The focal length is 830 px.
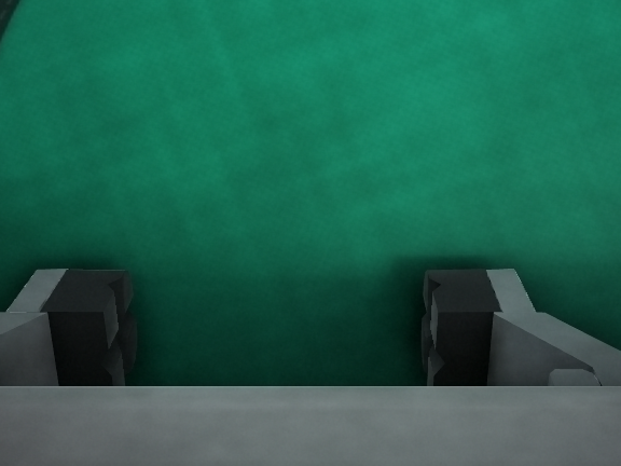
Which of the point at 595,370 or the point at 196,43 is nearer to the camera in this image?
the point at 595,370

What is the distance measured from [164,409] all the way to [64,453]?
1.1cm

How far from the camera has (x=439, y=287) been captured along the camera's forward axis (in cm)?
12.8

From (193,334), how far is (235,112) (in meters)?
0.040

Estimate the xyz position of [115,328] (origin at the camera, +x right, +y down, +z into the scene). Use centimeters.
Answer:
(-3.0, 1.5, 12.9)

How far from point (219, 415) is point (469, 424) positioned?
0.081ft

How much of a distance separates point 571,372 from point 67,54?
0.105 meters

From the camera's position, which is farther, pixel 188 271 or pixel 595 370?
pixel 188 271

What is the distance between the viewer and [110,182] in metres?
0.150

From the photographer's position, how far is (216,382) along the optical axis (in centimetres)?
14.4

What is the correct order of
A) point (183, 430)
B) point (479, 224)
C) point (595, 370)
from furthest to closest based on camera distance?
point (479, 224), point (595, 370), point (183, 430)

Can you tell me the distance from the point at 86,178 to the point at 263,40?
4.1 cm

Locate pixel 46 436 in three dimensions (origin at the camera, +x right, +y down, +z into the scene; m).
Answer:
(-0.025, 0.020, 0.080)

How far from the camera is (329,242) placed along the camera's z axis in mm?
146

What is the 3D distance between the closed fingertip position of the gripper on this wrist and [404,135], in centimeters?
3.7

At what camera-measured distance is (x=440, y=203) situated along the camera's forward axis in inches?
5.73

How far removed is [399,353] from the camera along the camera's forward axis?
0.470ft

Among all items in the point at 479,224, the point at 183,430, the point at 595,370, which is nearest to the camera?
the point at 183,430

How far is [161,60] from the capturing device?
152mm

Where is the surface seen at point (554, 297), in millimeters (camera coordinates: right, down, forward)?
(42, 11, 143)

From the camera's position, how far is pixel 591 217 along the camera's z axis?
5.68 inches

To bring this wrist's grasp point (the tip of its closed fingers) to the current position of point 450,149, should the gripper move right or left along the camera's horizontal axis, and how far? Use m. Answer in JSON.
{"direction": "right", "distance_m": 0.030}

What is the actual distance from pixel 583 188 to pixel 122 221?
8.2 centimetres

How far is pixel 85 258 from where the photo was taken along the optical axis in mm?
148

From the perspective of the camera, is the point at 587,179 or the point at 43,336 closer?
the point at 43,336

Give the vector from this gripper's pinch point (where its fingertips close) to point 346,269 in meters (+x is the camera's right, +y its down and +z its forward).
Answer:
(0.012, -0.006, 0.003)
